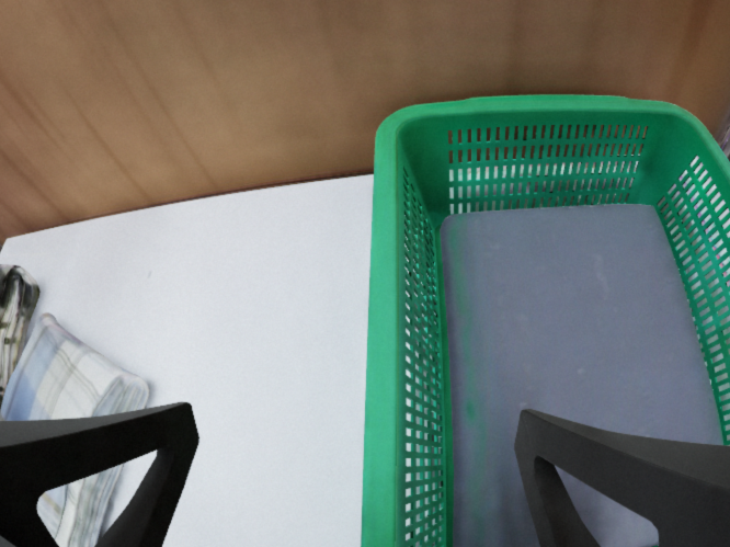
Q: What is the remaining forward travel for the fingers to reach the green plastic basket at 424,146, in centimeters?
A: roughly 19.3 cm
Q: What's the forward offset of pixel 396,320 from the fingertips along the tool axis, in centimeters?
A: roughly 8.5 cm
Q: displacement to pixel 699,50, fingertip origin, gripper axes
(Unit: centimeters)
A: 30.2 cm right, 20.6 cm up, 16.8 cm forward
Q: Along the approach direction, how far must the gripper still advance to reach pixel 362,380, in centimeters?
A: roughly 16.5 cm
Q: Sighting down the gripper, is pixel 396,320 within 2.6 cm of that line? Write 1 for yes and 0 for no.
A: 1
Q: How far is the green plastic basket at 424,146 displaced sideways from the gripper fingers, in centimeters?
A: 4.0 cm right
